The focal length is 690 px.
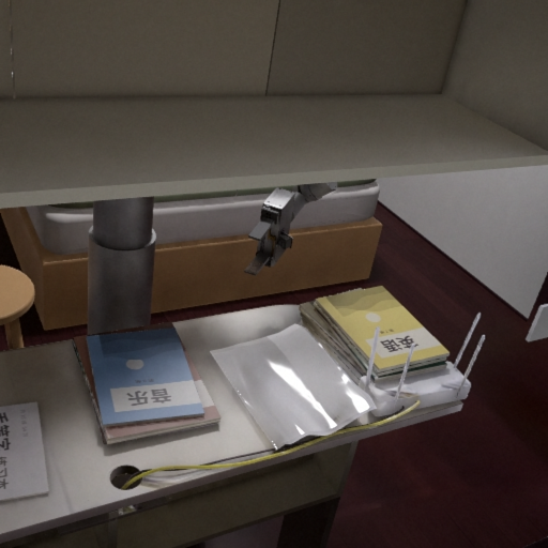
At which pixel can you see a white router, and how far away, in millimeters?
[406, 393], 1395 millimeters

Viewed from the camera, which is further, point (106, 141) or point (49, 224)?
point (49, 224)

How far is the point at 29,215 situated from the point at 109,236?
1.24 metres

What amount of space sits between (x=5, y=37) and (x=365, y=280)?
251.9 cm

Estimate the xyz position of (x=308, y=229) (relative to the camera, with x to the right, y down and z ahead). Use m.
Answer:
(0.150, -0.192, 3.001)

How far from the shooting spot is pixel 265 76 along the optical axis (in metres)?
1.15

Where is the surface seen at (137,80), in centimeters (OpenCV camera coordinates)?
(-20.6, -29.1, 104.8)

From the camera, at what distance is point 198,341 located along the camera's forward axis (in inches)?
59.17

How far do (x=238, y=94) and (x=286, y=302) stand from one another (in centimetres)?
194.8

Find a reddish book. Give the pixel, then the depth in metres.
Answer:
(201, 390), 1.345 metres

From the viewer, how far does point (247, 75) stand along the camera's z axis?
112.8 cm

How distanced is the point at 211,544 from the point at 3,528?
998 millimetres

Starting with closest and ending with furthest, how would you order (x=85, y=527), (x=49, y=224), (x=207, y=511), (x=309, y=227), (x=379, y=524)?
(x=85, y=527) → (x=207, y=511) → (x=379, y=524) → (x=49, y=224) → (x=309, y=227)

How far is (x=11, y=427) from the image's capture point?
3.973 feet

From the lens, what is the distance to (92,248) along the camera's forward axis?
1611 millimetres

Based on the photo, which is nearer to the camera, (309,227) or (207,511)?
(207,511)

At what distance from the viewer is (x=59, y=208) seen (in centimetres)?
245.5

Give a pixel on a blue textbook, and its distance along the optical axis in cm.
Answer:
(147, 385), 132.3 cm

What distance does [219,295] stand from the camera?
293.1cm

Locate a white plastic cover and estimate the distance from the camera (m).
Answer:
[274,387], 1.386 m

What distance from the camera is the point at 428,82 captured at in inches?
51.66
